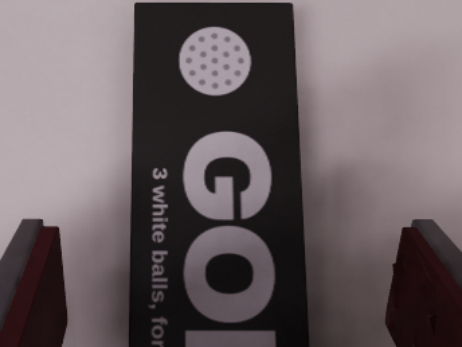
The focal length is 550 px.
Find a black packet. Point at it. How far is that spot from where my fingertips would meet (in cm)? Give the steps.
Where the fingertips would meet: pixel (225, 274), depth ≈ 9.8 cm
Black packet: pixel (211, 94), depth ≈ 13.6 cm
Ahead = object depth − fingertip depth = 13.6 − 9.8 = 3.8 cm
Right of the fingertips ≈ 0.0 cm
Down from the fingertips ≈ -3.4 cm
Total distance = √(ahead² + right² + down²) = √(3.8² + 0.0² + (-3.4)²) = 5.1 cm
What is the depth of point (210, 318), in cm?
12.5
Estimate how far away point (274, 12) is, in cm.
14.1
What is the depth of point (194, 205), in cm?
13.0
